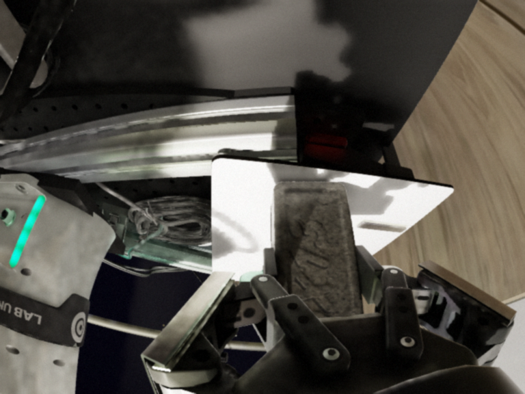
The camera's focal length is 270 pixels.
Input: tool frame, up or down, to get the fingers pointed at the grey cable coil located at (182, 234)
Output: Down.
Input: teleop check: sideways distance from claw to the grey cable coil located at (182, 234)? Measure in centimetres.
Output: 14.3 cm to the left.
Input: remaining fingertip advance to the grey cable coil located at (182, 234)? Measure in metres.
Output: 0.186 m.
